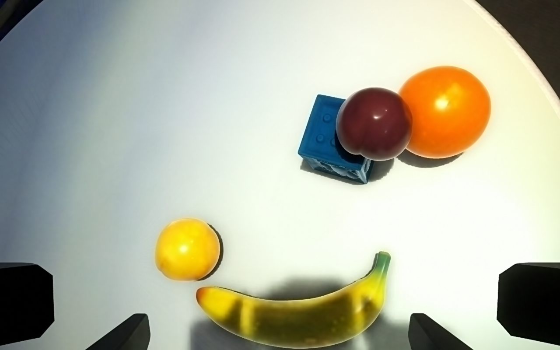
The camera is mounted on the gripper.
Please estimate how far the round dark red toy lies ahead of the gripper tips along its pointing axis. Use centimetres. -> 13.4 centimeters
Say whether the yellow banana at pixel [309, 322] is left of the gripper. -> no
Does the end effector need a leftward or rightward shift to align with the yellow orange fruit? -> left
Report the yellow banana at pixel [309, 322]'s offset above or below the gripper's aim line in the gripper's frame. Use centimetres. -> down: 10.9 centimeters
